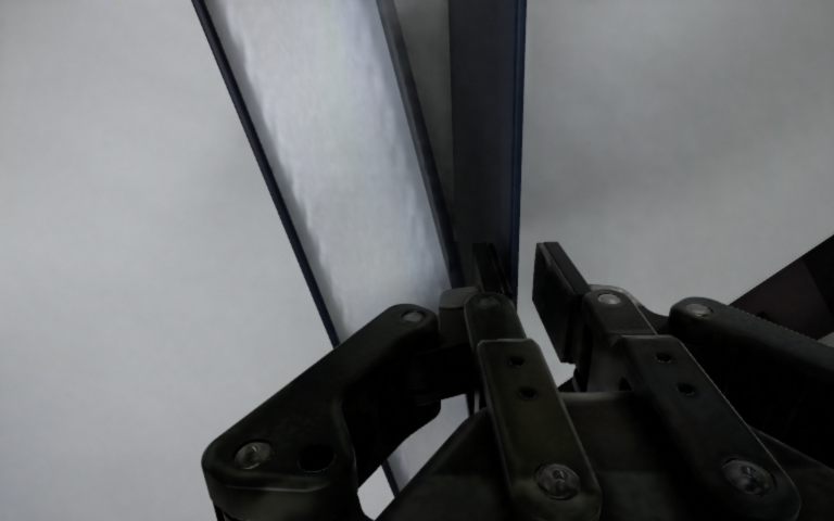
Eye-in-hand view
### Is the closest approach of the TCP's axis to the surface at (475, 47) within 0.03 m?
No.

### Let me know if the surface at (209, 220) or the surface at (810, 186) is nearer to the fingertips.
surface at (209, 220)

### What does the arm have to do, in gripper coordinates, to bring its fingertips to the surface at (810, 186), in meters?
0.266 right; 0.037 down; 0.223 forward

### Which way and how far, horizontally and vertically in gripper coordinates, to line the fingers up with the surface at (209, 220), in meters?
0.191 left; 0.064 down

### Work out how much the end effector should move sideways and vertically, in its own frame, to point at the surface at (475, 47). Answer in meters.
0.008 left; 0.065 up

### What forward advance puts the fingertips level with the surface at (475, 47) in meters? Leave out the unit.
0.068

